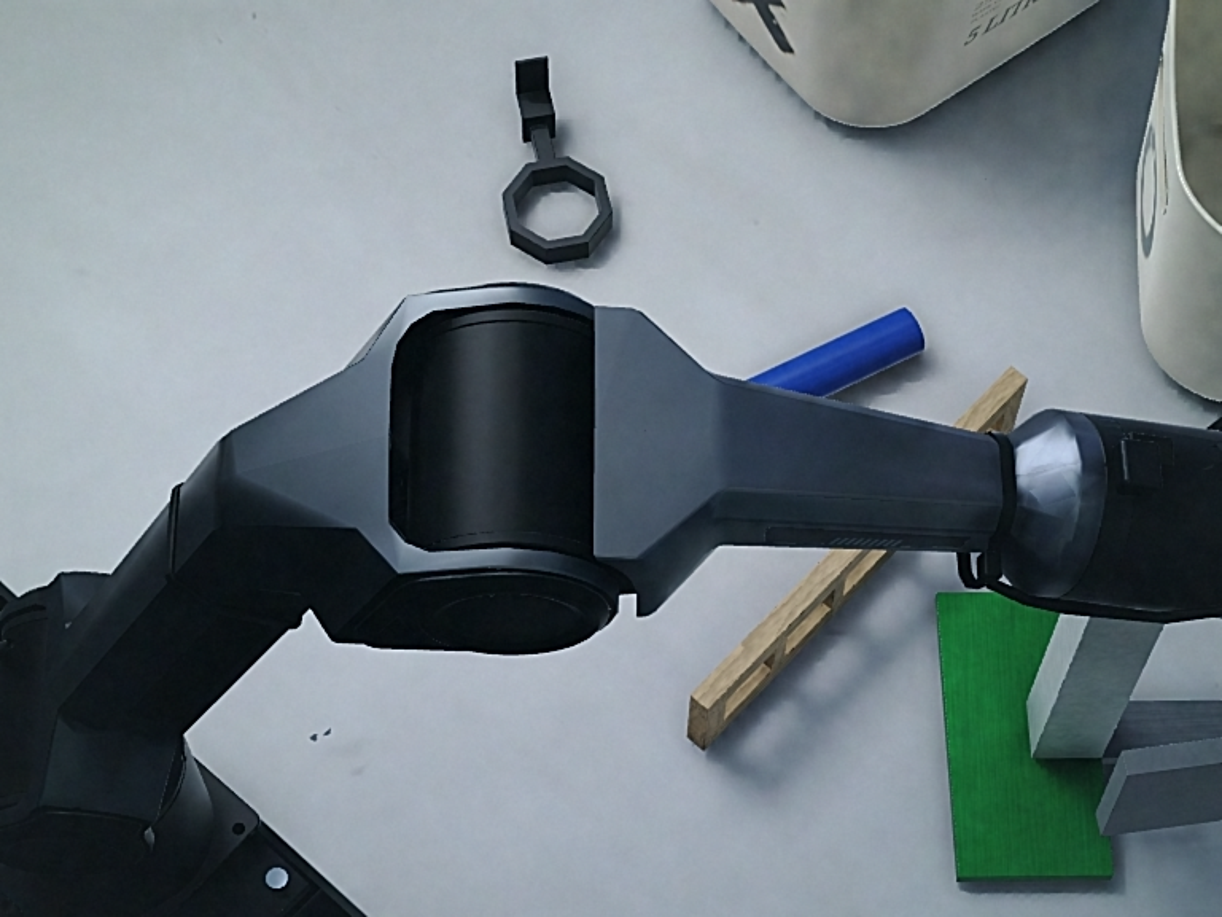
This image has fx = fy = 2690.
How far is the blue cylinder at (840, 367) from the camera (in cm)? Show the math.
Physical size ≈ 2.3 cm
Edges: (827, 340), (849, 386)
Apparent size = √((849 − 827)² + (386 − 340)²) = 51 px
Distance from the camera = focal length × physical size ÷ apparent size = 2690 × 2.3 ÷ 51 = 121.3 cm
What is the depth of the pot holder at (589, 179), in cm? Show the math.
Physical size ≈ 9.8 cm
Edges: (523, 59), (568, 261)
Apparent size = √((568 − 523)² + (261 − 59)²) = 207 px
Distance from the camera = focal length × physical size ÷ apparent size = 2690 × 9.8 ÷ 207 = 127.4 cm
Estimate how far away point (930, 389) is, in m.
1.24
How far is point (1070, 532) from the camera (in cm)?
78.3
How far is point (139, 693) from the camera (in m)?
0.90
